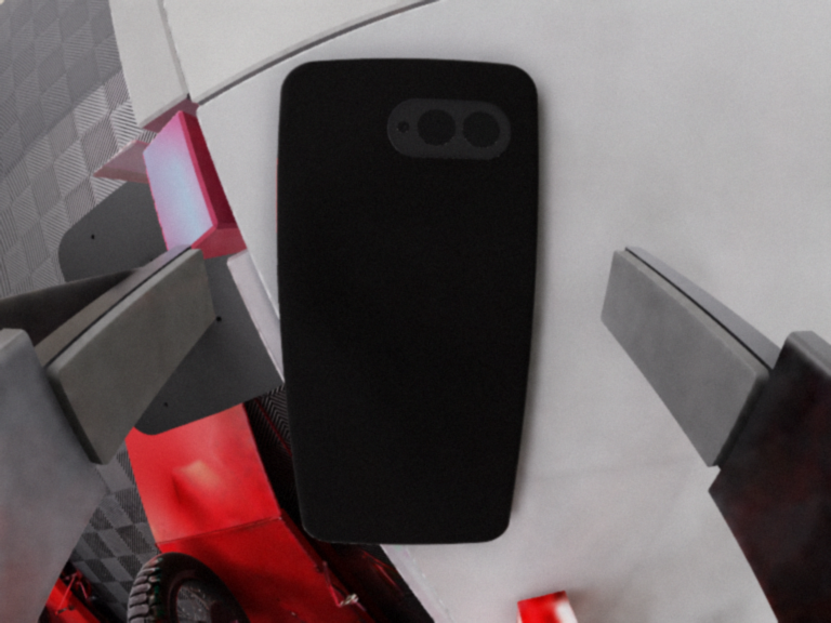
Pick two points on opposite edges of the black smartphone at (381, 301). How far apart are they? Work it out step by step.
Physical span ~ 7.7 cm
Edge pixels: (278, 301), (534, 301)
Span in the image = 534 - 278 = 256 px
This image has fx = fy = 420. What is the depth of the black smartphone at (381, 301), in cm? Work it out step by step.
Distance = focal length * physical span / span in the image = 420 * 7.7 / 256 = 12.6 cm
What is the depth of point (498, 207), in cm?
11.7
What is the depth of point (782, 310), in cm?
13.7
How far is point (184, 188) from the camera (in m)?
0.123
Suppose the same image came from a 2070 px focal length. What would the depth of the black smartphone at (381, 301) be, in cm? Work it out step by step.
Distance = focal length * physical span / span in the image = 2070 * 7.7 / 256 = 62.3 cm
